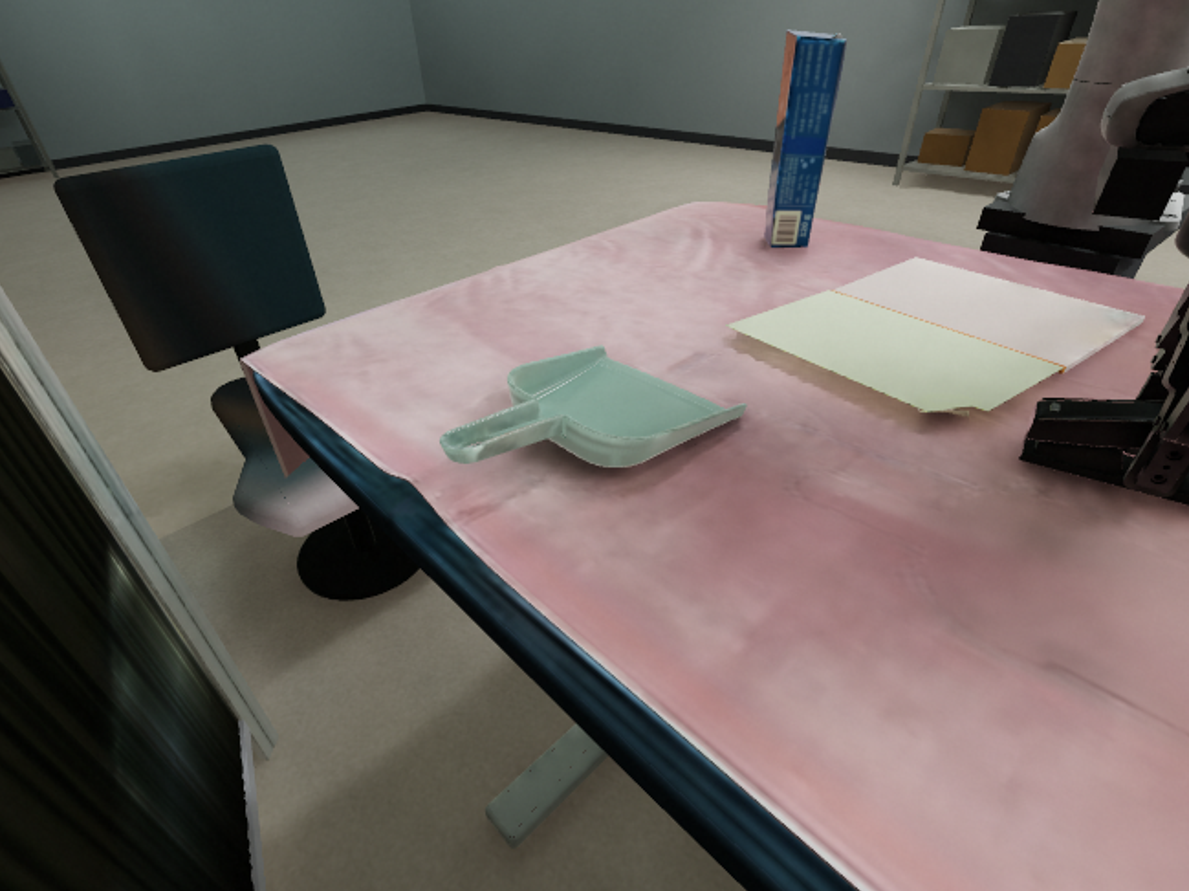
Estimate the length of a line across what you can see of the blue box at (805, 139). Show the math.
Actual span ≈ 5.8 cm
Edges: (775, 136), (827, 142)
Span in the image = √((827 - 775)² + (142 - 136)²) = 52 px
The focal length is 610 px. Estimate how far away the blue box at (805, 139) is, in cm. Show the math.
Distance = focal length · actual span / span in the image = 610 · 5.8 / 52 = 68.0 cm
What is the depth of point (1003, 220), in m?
0.757
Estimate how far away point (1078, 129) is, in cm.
67.5
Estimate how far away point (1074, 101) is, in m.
0.677
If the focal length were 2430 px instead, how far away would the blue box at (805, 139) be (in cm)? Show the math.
Distance = focal length · actual span / span in the image = 2430 · 5.8 / 52 = 271.0 cm
